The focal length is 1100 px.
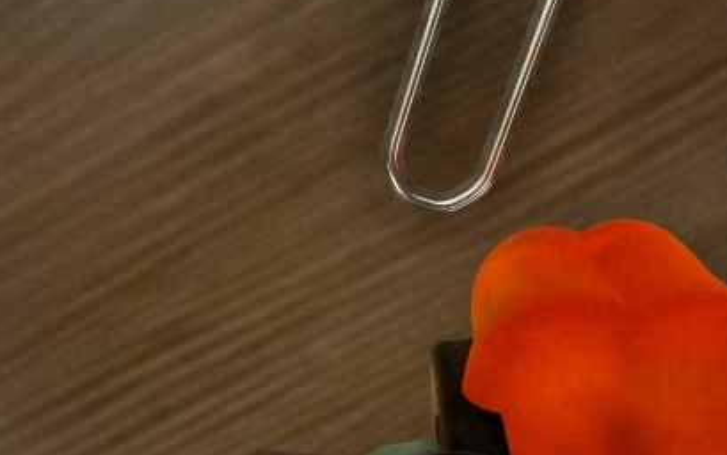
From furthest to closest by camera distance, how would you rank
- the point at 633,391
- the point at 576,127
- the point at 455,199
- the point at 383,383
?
the point at 383,383
the point at 576,127
the point at 455,199
the point at 633,391

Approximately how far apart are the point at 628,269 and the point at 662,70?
3.05 inches

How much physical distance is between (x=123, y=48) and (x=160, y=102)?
0.013 metres

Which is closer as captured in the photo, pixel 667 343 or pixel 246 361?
pixel 667 343

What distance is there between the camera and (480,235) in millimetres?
235

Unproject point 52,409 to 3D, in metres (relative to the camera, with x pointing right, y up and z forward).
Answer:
(-0.070, -0.041, 0.251)

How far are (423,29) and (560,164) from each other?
5.0 cm

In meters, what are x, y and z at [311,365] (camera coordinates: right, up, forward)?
(-0.011, -0.031, 0.246)

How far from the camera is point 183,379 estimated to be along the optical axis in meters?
0.248

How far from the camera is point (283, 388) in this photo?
24.8 centimetres

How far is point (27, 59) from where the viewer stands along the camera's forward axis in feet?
0.737

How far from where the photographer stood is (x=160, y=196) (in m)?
0.234

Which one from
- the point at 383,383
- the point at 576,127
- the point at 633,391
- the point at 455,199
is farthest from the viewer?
the point at 383,383

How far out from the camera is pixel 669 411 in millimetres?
136

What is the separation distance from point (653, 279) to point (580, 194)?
83mm

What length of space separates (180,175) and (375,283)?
4.8cm

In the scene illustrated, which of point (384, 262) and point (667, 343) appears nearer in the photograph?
point (667, 343)

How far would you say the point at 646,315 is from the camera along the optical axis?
14.1 cm

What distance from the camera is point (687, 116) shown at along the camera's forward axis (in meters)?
0.225

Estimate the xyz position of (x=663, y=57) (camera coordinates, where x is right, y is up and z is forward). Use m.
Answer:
(0.061, 0.035, 0.221)

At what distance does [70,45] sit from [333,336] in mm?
83

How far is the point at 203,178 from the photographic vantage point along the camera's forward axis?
0.232 m

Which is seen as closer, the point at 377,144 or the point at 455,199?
the point at 455,199
